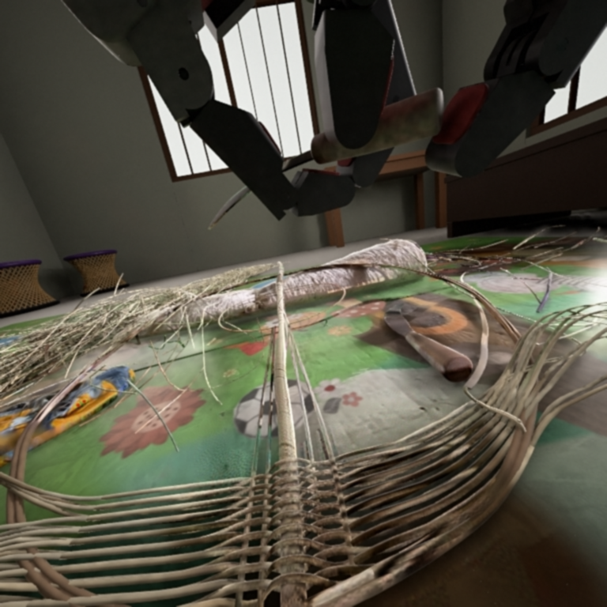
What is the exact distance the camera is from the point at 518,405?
0.166m

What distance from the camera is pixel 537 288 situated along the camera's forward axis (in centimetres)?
39.0

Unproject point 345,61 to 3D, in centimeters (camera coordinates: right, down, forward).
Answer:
(2.1, -12.0, 11.8)

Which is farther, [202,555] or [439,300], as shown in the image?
[439,300]

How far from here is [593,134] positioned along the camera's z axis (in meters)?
0.649

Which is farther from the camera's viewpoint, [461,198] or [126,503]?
[461,198]

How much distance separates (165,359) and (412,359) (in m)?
0.367

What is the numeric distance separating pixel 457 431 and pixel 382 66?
21.9cm

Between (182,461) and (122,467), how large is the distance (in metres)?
0.053

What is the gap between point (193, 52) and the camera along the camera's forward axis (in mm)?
145

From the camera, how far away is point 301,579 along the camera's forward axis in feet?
0.329

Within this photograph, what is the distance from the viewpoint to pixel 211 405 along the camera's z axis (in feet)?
0.819

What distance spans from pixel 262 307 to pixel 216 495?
0.368 meters

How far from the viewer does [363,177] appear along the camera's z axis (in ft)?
0.692

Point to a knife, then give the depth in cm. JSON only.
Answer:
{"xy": [455, 363], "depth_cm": 20.9}

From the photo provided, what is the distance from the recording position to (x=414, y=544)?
10.9 cm

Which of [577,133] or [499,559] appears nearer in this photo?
[499,559]

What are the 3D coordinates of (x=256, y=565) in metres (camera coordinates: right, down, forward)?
(-0.022, 0.123, 0.112)
